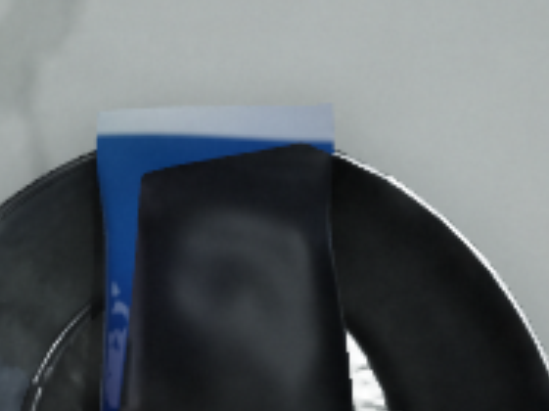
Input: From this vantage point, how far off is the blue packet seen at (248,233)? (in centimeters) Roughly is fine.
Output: 11 cm
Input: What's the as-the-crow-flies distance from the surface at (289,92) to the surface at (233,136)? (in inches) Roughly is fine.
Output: 2 in
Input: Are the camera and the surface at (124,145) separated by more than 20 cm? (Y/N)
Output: N
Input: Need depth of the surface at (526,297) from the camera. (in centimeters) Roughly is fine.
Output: 15 cm
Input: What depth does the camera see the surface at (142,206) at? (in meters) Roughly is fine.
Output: 0.11 m
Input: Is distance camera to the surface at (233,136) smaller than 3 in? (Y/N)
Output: N
